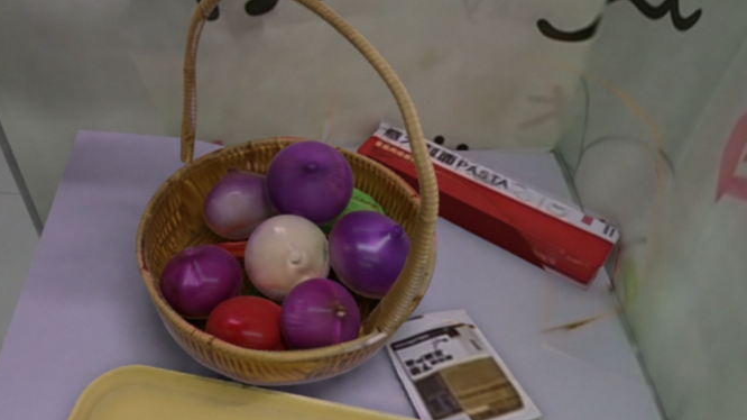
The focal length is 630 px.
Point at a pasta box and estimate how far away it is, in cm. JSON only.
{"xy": [574, 234], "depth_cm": 63.5}
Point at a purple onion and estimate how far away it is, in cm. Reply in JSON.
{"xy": [321, 188], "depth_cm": 54.6}
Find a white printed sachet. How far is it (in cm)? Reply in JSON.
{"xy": [446, 356], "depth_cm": 56.7}
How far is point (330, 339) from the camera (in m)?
0.49
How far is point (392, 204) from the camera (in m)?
0.61
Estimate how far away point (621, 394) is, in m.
0.56
